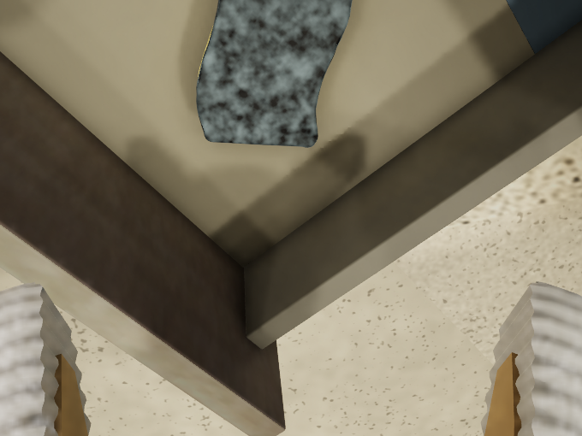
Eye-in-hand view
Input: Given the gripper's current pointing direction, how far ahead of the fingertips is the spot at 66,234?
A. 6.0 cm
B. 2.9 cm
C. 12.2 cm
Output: A
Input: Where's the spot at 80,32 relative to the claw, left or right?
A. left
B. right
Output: A
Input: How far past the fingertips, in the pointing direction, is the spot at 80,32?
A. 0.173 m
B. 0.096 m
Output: A
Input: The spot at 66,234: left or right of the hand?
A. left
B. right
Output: A
